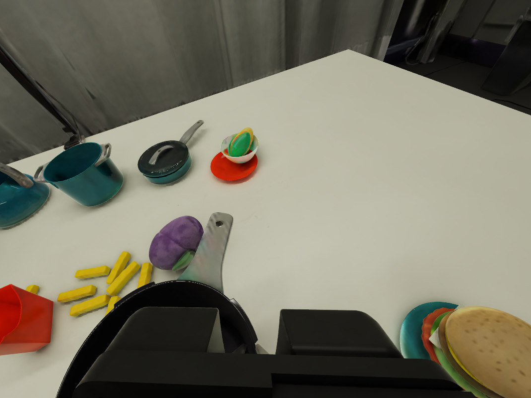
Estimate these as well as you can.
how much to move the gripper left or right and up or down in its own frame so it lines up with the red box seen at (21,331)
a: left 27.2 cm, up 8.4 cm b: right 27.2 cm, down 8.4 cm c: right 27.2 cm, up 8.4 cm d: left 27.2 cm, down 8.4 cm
d
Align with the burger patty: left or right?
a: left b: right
b
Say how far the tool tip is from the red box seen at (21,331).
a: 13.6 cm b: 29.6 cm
b
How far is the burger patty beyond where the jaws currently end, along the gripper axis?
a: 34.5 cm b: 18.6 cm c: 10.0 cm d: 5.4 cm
d
